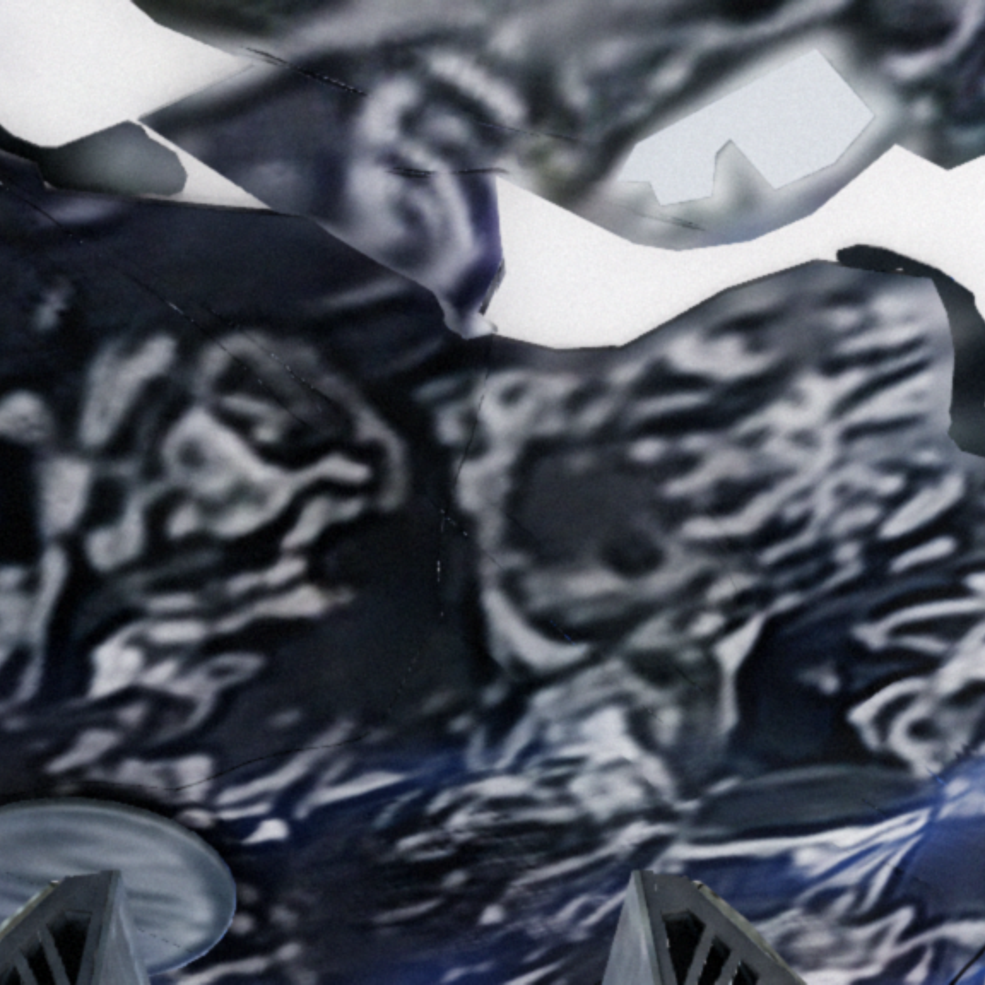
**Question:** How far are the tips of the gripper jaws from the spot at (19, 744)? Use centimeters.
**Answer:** 4.3 cm

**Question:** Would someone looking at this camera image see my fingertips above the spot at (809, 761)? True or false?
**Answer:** false

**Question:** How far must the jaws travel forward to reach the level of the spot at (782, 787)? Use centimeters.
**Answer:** 2.9 cm

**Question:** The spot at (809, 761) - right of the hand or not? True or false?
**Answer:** true

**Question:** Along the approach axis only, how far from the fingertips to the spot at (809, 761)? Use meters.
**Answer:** 0.029 m

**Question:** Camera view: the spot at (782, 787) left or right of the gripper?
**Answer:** right

